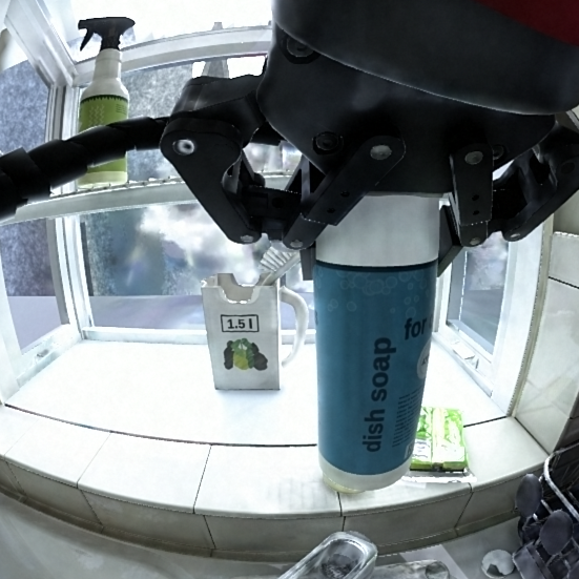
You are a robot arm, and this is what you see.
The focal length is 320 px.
| distance from camera to the white carton-shaped jug at pixel (245, 358) | 484 millimetres |
| point-to-point distance the white carton-shaped jug at pixel (245, 358)–the spot at pixel (298, 135) | 442 millimetres |
| distance camera to the spray bottle at pixel (107, 94) | 285 millimetres |
| farther-by the spot at pixel (295, 443) vs the spot at pixel (298, 135) | 307 millimetres |
| the spot at pixel (268, 526) distance from lens | 277 millimetres |
| depth of the spot at pixel (108, 140) | 70 millimetres |
| depth order the spot at pixel (537, 466) vs the spot at pixel (67, 458) - farther | the spot at pixel (67, 458) |
